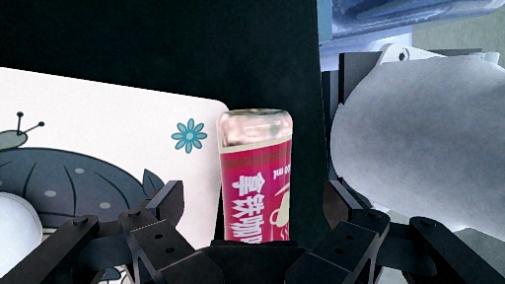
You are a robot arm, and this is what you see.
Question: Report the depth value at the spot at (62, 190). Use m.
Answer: 0.172 m

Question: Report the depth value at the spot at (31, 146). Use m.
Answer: 0.161 m

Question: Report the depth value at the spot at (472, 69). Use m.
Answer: 0.173 m

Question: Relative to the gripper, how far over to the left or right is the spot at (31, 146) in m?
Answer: 0.147 m to the left

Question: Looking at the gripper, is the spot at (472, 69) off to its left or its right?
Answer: Right

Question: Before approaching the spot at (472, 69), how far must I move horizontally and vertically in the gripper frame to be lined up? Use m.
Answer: 0.155 m to the right, then 0.076 m up

